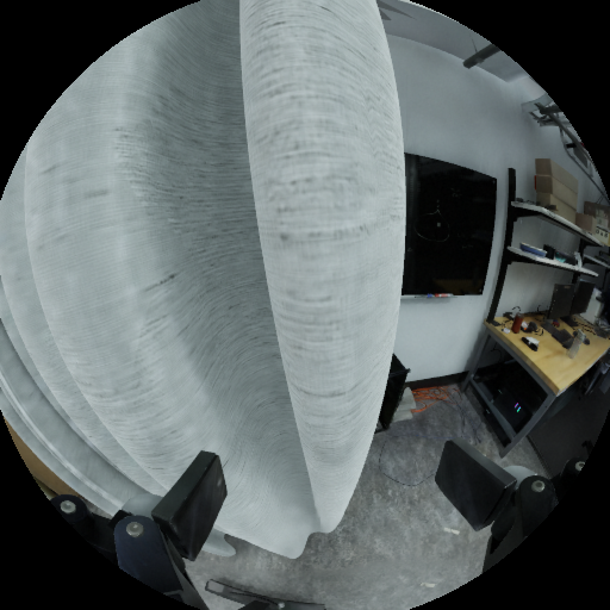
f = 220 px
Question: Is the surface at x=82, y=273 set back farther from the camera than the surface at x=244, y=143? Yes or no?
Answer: No.

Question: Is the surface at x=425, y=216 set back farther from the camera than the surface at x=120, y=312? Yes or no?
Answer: Yes.

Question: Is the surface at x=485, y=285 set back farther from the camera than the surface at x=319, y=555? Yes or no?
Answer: Yes.

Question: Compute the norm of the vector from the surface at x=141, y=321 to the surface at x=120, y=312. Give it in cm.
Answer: Approx. 1.1 centimetres.

